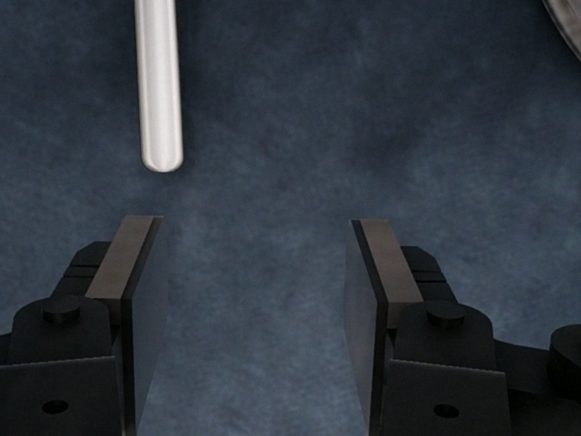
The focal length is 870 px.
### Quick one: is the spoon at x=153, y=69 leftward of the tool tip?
Yes.

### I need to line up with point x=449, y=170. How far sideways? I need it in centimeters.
Right: 4.3 cm.

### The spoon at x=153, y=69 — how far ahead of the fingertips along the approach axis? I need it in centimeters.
4.3 cm.

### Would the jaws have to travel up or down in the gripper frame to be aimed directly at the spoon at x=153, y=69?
Up.

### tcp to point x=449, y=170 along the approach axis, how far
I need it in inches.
1.8 in.

